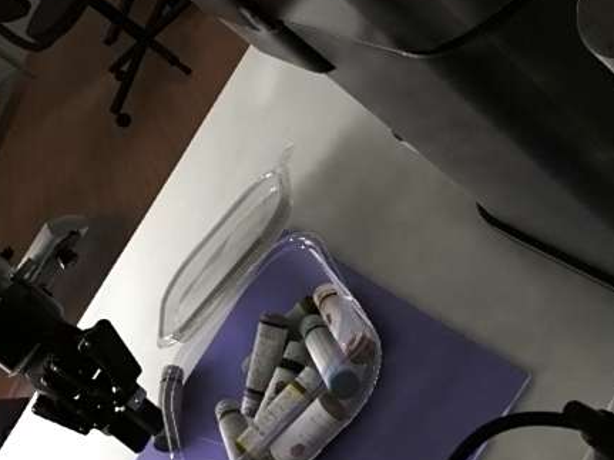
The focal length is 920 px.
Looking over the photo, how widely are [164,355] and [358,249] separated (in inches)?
9.97

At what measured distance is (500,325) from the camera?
591 millimetres

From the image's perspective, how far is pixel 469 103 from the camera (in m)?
0.371

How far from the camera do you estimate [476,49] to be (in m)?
0.336

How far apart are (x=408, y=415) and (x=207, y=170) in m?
0.492

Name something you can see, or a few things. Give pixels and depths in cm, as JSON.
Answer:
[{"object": "white bottle", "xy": [278, 331], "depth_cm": 69.0}]

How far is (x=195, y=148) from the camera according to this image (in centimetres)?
107.7

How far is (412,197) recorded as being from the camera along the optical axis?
2.372 feet

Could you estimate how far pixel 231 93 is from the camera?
1.080m

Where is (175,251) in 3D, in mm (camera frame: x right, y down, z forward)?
(-142, 23, 980)

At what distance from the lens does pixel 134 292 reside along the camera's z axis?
100.6cm

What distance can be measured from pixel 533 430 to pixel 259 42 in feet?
0.875

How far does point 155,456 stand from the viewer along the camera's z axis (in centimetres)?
79.7

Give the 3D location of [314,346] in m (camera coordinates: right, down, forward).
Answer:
(0.004, 0.084, 0.667)

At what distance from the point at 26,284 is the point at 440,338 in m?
0.348
